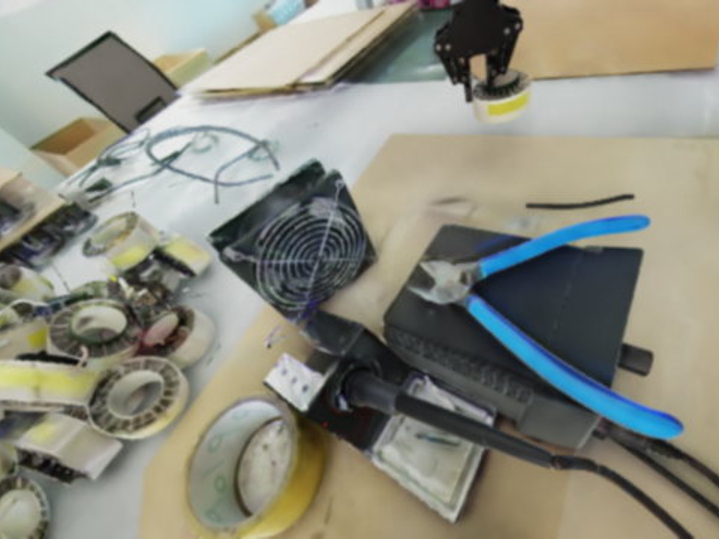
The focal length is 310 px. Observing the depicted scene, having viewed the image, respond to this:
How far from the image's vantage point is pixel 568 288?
0.175 meters

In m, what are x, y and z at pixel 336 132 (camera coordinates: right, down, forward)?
(-0.034, -0.252, 0.574)

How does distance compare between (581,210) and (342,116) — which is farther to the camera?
(342,116)

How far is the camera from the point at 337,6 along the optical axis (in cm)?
116.1

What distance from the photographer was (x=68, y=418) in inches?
11.34

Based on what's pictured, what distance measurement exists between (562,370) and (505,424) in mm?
102

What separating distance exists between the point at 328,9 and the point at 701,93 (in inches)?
49.02

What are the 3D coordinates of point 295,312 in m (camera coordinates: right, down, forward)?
(-0.060, 0.044, 0.325)

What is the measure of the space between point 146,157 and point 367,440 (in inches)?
33.60

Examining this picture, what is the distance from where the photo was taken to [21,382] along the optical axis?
25.6cm

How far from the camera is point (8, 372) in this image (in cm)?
25.8

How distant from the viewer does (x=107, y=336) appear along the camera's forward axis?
1.261 feet

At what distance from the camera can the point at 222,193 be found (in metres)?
0.571

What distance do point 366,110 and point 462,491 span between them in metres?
0.603

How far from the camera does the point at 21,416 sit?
31.6 centimetres

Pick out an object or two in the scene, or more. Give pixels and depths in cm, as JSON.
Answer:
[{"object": "cardboard sheets", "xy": [300, 54], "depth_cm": 83.6}, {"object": "black fan", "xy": [300, 271], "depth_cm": 30.8}, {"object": "yellow tape roll", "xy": [210, 472], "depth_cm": 24.7}, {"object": "black soldering iron", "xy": [358, 385], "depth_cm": 20.4}]

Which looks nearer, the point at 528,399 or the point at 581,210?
the point at 528,399

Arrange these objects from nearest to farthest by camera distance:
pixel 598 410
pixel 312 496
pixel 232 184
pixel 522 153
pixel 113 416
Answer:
pixel 598 410 < pixel 312 496 < pixel 113 416 < pixel 522 153 < pixel 232 184
